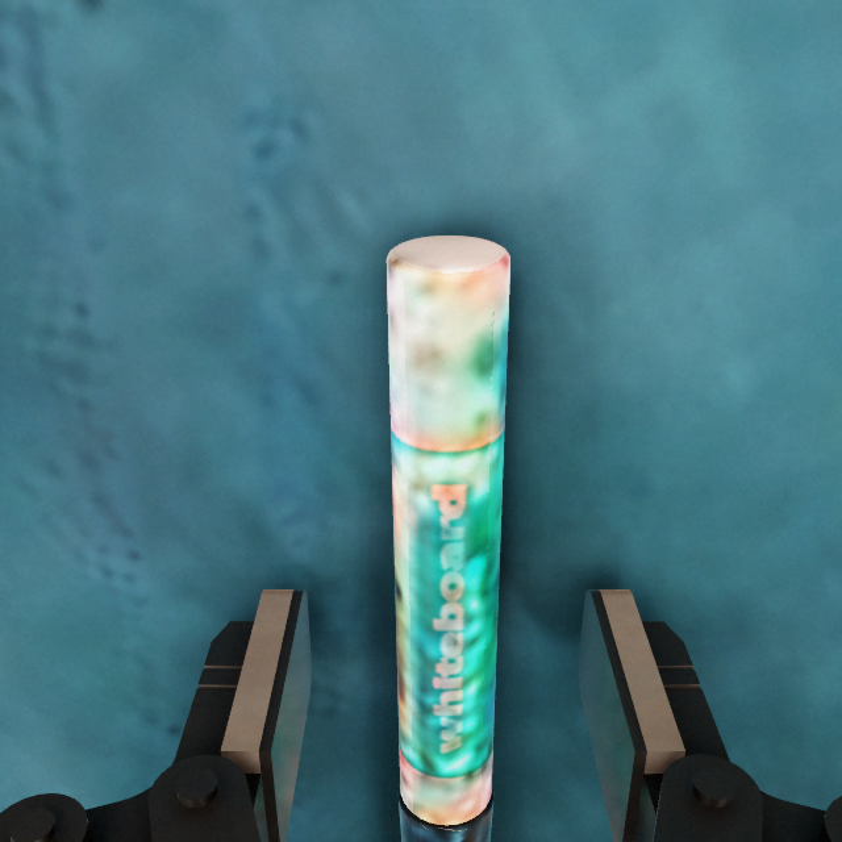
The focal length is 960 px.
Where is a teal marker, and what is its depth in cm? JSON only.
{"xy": [433, 384], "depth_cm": 12.8}
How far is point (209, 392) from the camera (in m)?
0.147
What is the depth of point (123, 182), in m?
0.132
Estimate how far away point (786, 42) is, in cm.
12.4
